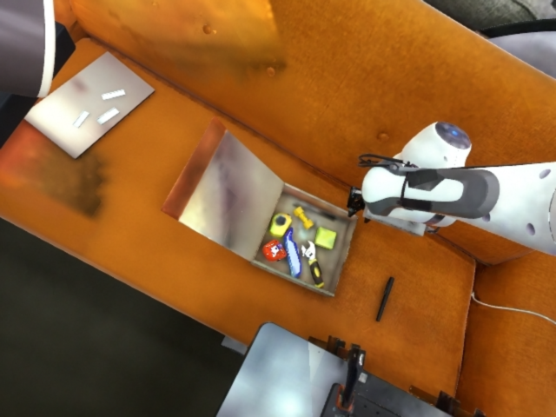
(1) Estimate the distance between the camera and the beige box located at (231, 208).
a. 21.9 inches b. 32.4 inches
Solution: b
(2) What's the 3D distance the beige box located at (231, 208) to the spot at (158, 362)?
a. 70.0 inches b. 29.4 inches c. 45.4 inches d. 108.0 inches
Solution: b
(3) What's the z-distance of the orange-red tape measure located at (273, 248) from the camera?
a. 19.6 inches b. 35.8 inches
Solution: b
